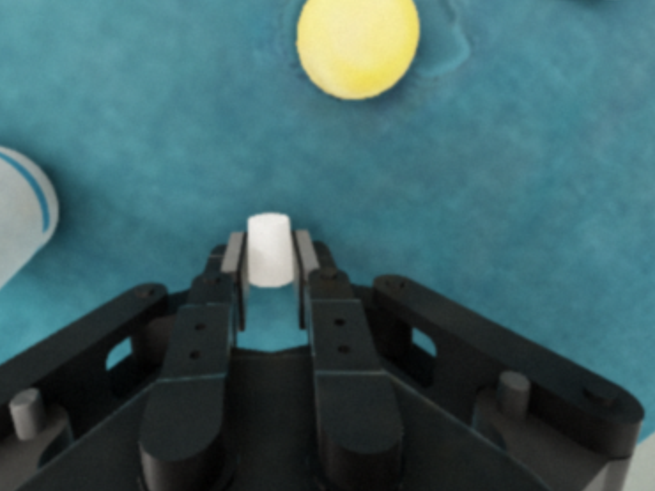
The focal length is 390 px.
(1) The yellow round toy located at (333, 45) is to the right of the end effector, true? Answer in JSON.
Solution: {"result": true}
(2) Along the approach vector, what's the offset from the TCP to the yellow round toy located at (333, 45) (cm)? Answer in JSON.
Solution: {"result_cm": 0.6}
